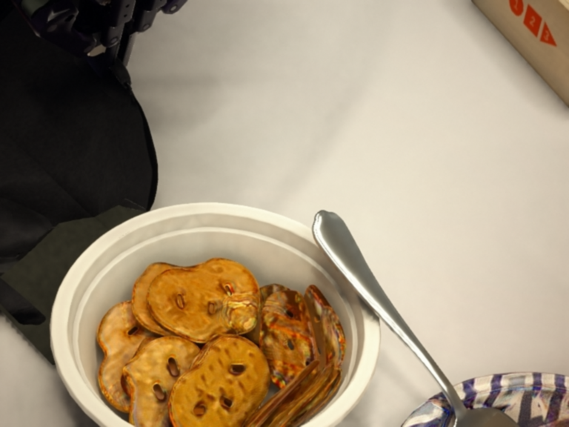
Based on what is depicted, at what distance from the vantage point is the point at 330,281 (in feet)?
2.151

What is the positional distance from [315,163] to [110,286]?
0.180m

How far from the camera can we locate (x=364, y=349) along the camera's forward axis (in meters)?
0.616

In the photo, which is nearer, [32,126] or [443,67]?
[32,126]

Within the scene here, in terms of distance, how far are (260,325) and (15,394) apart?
12.7 centimetres

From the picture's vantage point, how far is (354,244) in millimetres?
632

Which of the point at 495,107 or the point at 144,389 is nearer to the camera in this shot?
the point at 144,389

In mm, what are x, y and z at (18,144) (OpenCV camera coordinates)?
(-154, -40, 759)

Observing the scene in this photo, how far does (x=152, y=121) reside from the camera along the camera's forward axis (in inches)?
31.51

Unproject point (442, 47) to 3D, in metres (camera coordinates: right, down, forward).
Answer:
(0.105, -0.110, 0.869)

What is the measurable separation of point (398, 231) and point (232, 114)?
13.4 centimetres

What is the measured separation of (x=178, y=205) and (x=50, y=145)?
120mm

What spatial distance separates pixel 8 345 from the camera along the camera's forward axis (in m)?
0.677

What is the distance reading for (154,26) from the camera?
0.864 metres

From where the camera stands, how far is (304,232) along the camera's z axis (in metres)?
0.664

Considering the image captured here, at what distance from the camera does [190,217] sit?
668 mm

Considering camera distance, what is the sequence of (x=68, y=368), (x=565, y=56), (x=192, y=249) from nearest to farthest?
(x=68, y=368)
(x=192, y=249)
(x=565, y=56)
